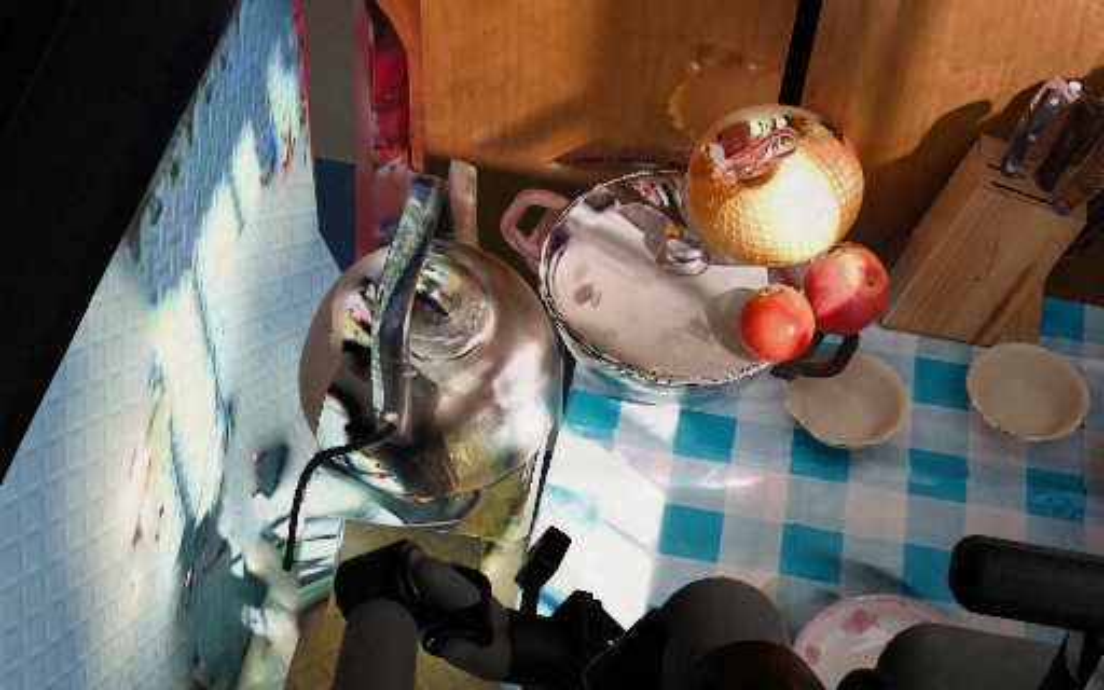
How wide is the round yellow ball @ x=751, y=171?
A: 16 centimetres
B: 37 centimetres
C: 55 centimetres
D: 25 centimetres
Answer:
A
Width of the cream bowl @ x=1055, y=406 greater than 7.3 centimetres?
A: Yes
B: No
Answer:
A
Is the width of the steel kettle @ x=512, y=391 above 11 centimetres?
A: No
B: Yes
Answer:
B
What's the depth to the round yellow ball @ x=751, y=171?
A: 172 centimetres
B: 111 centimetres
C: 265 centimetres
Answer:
A
